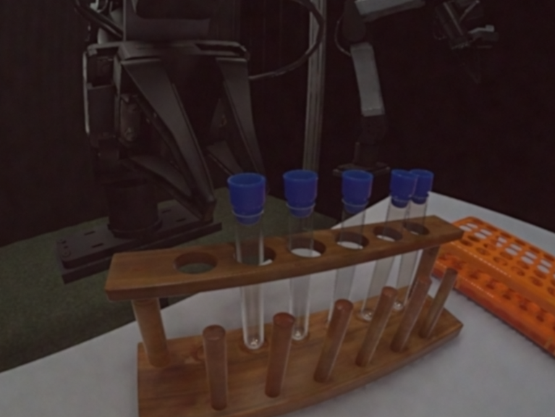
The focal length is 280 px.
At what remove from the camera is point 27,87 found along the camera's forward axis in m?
1.066

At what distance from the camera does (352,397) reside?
144 millimetres

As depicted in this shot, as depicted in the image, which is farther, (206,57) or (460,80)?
(460,80)

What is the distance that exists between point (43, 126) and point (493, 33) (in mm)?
2039

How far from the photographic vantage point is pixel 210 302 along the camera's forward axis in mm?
224

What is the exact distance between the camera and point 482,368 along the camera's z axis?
6.01 inches

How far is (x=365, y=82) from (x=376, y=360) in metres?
0.679

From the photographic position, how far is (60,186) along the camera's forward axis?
140.7cm

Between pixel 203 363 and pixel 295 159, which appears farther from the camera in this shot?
pixel 295 159

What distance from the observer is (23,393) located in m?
0.099

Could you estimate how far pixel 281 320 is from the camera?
0.365ft

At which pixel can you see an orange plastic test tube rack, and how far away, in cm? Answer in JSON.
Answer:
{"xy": [523, 287], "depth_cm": 17.9}

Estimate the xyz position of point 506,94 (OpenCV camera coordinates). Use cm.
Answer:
(116.3, -56.8, 102.1)

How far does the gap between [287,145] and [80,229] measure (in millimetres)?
1561

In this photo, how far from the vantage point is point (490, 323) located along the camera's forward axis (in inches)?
7.76

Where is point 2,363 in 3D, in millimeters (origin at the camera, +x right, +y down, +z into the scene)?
(-913, 525, 521)

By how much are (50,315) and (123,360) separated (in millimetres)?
1064

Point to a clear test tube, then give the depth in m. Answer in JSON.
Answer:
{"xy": [300, 244], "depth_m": 0.141}

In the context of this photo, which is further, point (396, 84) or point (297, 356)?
point (396, 84)
